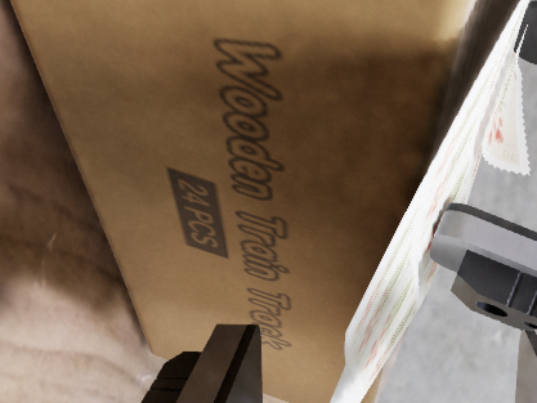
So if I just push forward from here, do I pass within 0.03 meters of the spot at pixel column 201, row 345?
No
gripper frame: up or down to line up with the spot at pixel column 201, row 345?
Down
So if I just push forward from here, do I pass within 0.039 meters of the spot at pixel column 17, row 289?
No
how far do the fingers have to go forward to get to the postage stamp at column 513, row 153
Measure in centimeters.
~4.6 centimeters
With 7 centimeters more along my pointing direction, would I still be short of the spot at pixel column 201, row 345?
Yes
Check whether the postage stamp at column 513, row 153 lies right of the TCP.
Yes
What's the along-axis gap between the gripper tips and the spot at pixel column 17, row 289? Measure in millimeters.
~32 millimeters
